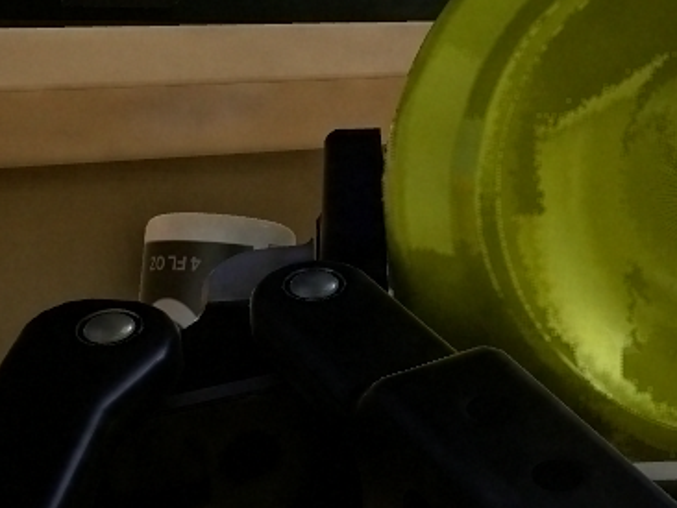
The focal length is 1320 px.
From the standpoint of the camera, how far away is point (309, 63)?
28.8cm

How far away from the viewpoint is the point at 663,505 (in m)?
0.085

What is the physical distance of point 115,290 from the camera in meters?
0.376

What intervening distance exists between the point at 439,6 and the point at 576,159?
93.3 centimetres

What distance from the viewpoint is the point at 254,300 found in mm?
121

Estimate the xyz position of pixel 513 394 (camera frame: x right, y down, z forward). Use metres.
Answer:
(0.013, 0.010, 0.097)

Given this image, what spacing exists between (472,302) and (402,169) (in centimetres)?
1.5

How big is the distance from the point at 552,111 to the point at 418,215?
0.64 inches

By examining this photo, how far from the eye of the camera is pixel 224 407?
0.117 meters

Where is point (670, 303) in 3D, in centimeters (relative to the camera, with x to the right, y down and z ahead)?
(3.3, 0.5, 12.9)

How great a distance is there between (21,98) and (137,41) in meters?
0.027

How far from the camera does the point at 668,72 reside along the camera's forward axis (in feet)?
0.422

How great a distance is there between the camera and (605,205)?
0.424 feet

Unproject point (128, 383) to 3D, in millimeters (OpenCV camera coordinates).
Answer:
(-17, 11, 110)

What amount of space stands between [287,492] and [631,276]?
40 mm

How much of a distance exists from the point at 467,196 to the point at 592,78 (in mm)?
17

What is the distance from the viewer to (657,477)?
10.0cm

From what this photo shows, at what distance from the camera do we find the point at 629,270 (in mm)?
129
